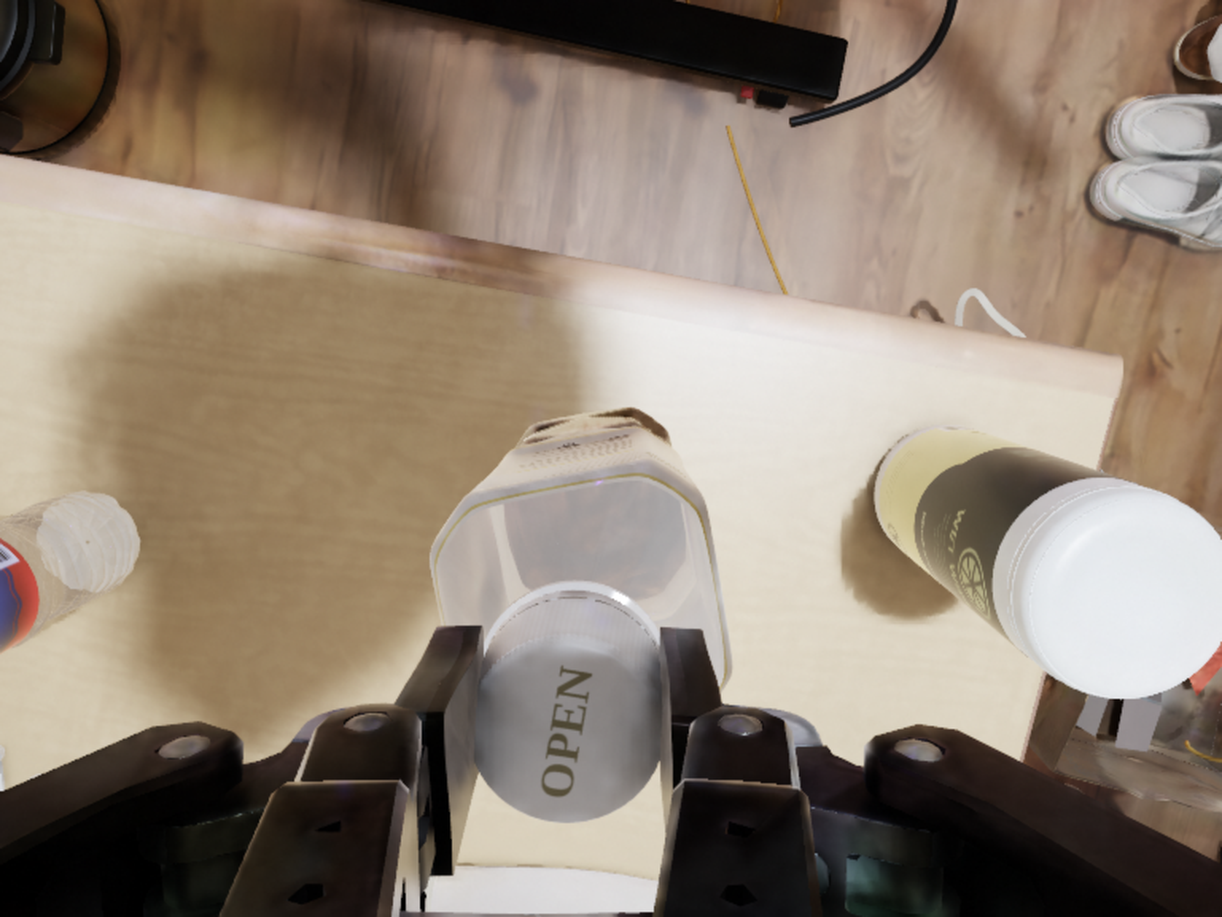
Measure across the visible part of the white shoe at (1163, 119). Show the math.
Physical size ≈ 8.0 cm
Opposite edges: (1163, 94), (1163, 157)
Size in the image = 157 - 94 = 63 px
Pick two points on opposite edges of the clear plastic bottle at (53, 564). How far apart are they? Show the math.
Physical size ≈ 6.1 cm
Opposite edges: (20, 510), (79, 607)
Size in the image = √((79 - 20)² + (607 - 510)²) = 114 px
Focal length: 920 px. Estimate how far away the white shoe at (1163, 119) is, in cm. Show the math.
Depth = focal length × physical size / size in the image = 920 × 8.0 / 63 = 116.8 cm
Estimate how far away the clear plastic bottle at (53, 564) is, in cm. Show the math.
Depth = focal length × physical size / size in the image = 920 × 6.1 / 114 = 49.2 cm
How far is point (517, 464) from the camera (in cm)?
24.0
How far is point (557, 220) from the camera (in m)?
1.279
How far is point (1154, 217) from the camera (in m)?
1.227
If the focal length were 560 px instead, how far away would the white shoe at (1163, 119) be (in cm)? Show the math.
Depth = focal length × physical size / size in the image = 560 × 8.0 / 63 = 71.1 cm
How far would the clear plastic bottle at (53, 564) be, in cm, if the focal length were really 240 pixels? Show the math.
Depth = focal length × physical size / size in the image = 240 × 6.1 / 114 = 12.8 cm
